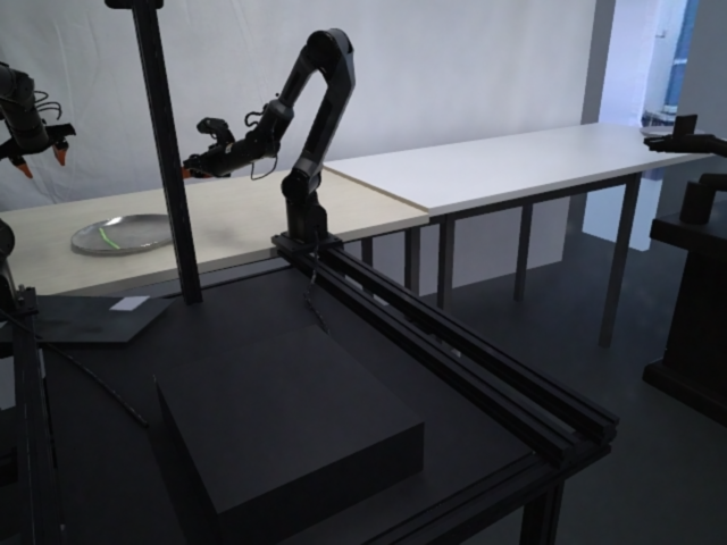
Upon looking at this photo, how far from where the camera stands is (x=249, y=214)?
1.489 meters

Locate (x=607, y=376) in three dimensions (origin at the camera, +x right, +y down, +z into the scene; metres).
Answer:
(0.910, 0.388, 2.032)

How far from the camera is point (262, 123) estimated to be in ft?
3.688

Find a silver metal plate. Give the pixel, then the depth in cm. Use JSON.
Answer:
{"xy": [120, 229], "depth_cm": 138.7}

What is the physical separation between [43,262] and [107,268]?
163mm

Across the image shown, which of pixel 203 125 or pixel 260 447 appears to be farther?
pixel 203 125

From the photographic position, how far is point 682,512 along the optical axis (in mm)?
1457

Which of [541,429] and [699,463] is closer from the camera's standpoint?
[541,429]

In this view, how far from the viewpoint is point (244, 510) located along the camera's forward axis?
499 millimetres

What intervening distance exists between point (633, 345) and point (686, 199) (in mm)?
747

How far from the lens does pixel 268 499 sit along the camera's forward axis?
20.06 inches

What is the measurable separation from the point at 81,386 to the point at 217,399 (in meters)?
0.280

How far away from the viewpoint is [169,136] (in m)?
0.899

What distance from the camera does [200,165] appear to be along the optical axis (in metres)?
1.208

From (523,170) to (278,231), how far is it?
89.8 centimetres

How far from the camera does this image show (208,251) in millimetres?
1237

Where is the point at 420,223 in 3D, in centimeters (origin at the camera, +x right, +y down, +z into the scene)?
(15.3, -13.2, 144.8)

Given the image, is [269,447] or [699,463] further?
[699,463]
